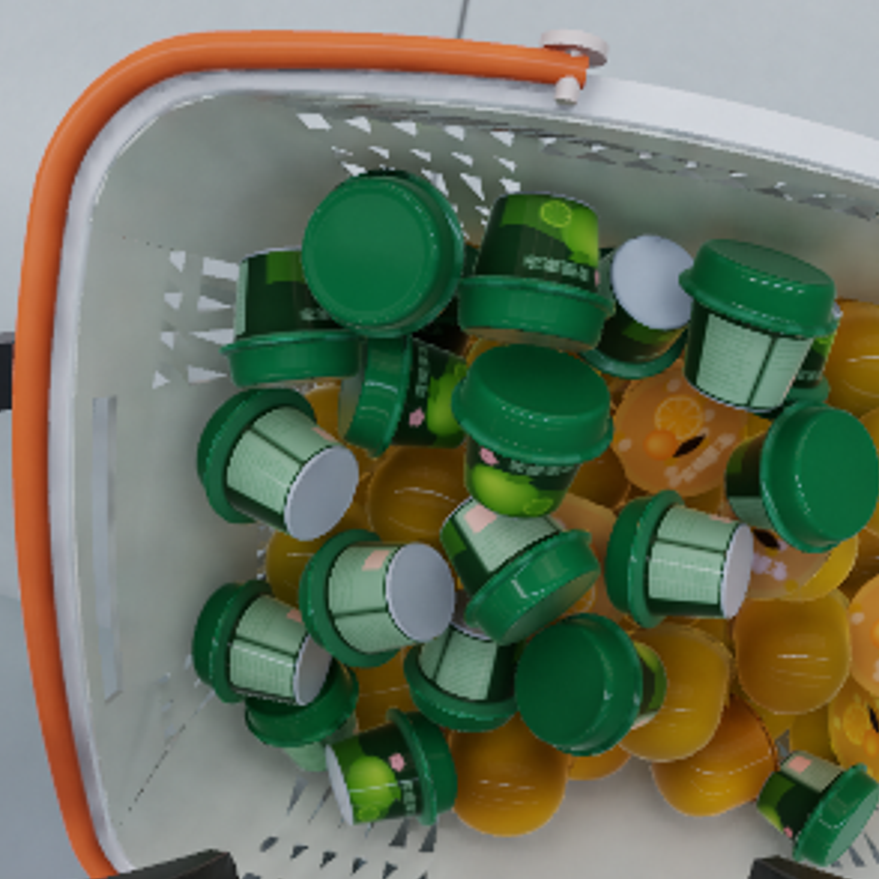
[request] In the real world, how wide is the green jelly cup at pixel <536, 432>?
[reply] It's about 5.1 cm across.
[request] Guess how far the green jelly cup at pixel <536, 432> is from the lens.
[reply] That's 22.5 cm.
